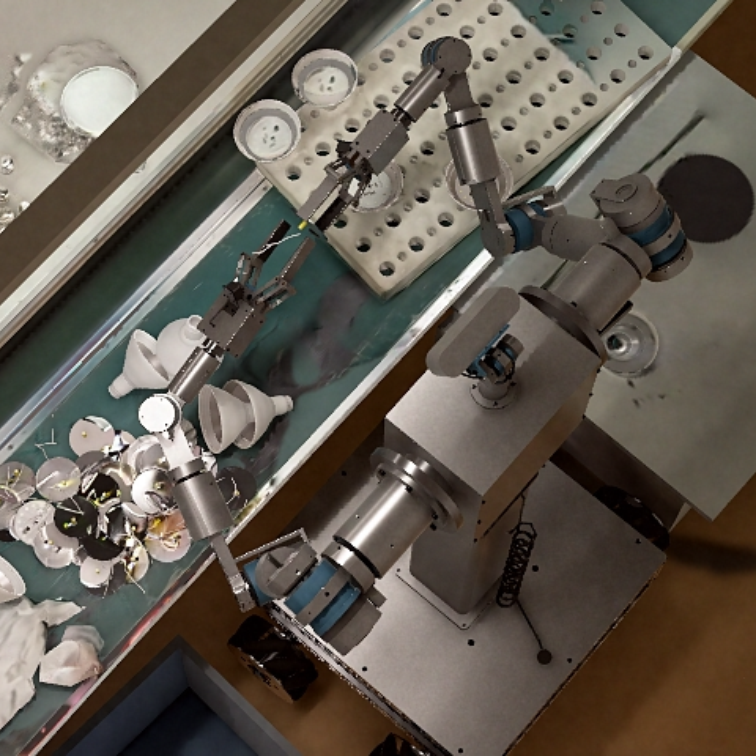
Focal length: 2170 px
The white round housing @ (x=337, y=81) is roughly twelve centimetres across.
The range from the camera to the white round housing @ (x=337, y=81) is three hundred eighty-six centimetres.
